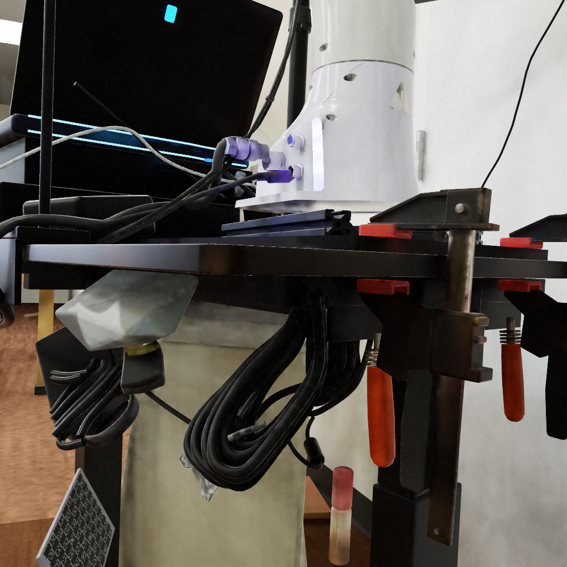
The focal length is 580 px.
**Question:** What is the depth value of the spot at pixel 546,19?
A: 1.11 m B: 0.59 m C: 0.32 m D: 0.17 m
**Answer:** A

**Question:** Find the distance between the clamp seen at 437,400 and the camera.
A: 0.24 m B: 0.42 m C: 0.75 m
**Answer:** B

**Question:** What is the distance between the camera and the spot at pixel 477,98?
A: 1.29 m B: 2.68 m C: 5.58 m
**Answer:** A

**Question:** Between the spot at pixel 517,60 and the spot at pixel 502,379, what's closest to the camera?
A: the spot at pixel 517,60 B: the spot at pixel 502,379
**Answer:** B

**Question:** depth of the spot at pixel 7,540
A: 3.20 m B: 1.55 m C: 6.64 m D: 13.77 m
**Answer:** B

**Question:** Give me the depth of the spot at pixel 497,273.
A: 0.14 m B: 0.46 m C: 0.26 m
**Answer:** B

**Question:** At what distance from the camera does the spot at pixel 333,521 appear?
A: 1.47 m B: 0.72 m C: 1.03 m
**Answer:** A

